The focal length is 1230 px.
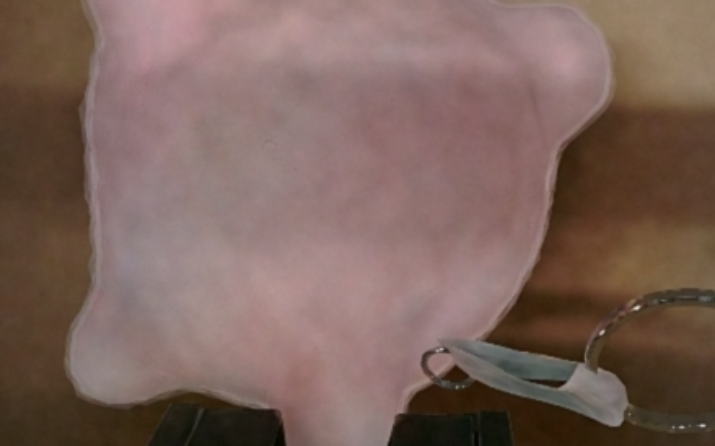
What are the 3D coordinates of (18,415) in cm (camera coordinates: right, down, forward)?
(-7.4, 4.2, 27.3)

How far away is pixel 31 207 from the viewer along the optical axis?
261mm

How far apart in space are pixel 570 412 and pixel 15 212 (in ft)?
0.412

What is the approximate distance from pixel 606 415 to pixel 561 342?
103mm

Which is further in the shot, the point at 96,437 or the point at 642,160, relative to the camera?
the point at 96,437

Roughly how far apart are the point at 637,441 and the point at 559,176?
0.062 meters

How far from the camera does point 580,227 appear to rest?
0.836ft

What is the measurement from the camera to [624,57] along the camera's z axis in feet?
0.805

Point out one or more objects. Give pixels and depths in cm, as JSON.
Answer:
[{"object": "pink doll", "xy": [263, 184], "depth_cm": 16.8}]

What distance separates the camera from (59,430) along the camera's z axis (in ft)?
0.898

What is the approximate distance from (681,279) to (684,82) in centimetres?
4.2

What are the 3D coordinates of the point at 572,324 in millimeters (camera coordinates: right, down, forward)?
(46, 22, 260)

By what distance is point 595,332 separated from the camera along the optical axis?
0.495 feet

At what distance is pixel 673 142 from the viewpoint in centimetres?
24.9

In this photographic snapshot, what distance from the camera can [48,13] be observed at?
0.822ft

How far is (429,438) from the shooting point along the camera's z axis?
6.36 inches
